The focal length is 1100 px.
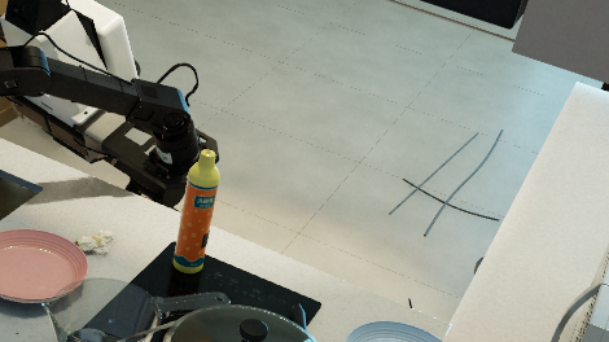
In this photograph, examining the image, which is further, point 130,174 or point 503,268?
point 130,174

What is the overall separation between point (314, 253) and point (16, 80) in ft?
5.950

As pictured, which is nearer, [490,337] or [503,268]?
[490,337]

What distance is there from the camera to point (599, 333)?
153.1 cm

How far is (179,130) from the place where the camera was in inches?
83.80

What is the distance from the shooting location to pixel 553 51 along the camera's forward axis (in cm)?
107.8

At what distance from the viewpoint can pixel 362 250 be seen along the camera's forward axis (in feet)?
12.031

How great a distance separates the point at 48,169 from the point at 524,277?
3.109ft

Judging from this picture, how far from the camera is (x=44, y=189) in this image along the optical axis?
2.060m

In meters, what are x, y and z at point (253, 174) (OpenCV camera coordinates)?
(-0.185, 0.012, 3.954)

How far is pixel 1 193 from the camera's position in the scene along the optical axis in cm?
210.8

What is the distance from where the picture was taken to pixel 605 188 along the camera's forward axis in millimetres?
2542

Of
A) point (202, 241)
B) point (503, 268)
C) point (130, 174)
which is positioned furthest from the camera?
point (130, 174)

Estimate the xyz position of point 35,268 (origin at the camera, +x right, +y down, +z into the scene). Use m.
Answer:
(-0.456, 0.166, 1.837)

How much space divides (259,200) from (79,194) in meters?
1.762

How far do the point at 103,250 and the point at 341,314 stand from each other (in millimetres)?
433

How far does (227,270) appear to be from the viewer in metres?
1.946
